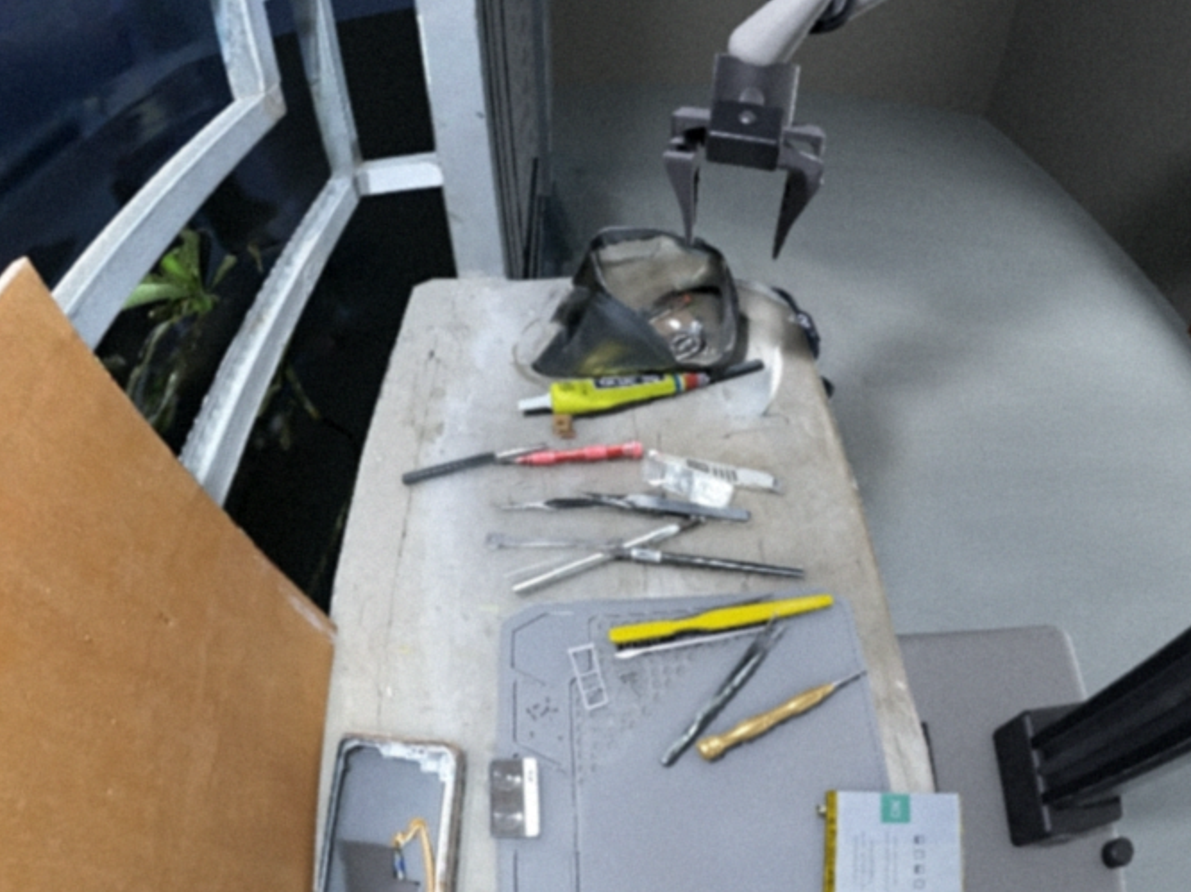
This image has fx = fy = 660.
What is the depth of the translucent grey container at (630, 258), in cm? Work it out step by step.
Real size ~ 14.9 cm
Edges: (560, 302), (738, 302)
Size in the image = 738 - 560 = 178 px
Distance from the camera = focal length * real size / size in the image = 660 * 14.9 / 178 = 55.2 cm
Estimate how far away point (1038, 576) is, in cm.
110.5
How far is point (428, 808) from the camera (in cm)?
34.0
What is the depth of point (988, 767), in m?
0.710
